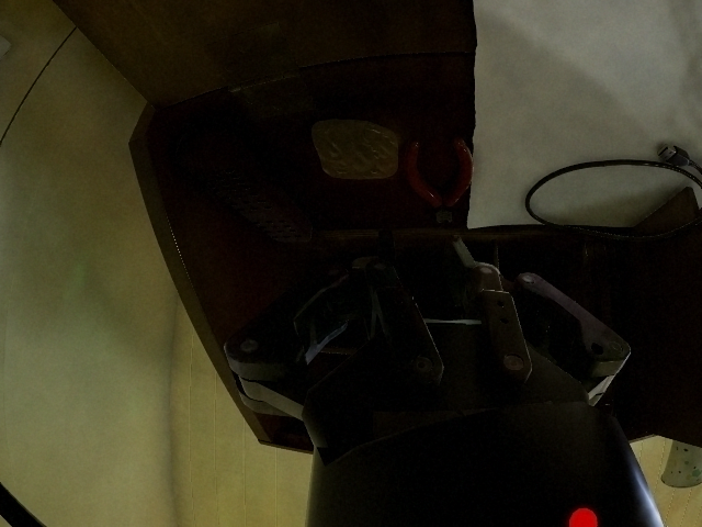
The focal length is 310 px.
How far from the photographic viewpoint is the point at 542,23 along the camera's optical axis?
0.086 metres

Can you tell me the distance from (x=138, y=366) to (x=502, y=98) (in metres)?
0.794

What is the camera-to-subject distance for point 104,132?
0.477 m

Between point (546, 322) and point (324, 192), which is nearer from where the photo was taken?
point (546, 322)

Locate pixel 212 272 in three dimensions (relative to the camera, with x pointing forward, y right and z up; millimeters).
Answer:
(231, -110, -7)

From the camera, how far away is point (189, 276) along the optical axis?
8.03 inches

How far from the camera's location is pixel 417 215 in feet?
0.984

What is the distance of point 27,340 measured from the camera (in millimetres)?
318

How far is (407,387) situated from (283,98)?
0.511 feet

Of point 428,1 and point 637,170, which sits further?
point 637,170

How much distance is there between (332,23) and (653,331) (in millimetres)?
370

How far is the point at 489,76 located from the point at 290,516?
0.799 m

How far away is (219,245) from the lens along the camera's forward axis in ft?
0.791

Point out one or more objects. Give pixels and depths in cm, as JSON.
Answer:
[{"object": "black cable", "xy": [679, 154], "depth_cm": 12.1}, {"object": "pliers", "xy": [457, 141], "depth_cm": 17.2}, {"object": "clear wrapper", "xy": [352, 138], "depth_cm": 18.5}]

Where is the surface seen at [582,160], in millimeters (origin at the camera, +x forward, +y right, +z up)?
(172, 166, 73)

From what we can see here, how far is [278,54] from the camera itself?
123 millimetres

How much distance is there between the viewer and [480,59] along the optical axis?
4.51 inches

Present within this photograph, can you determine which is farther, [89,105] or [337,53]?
[89,105]
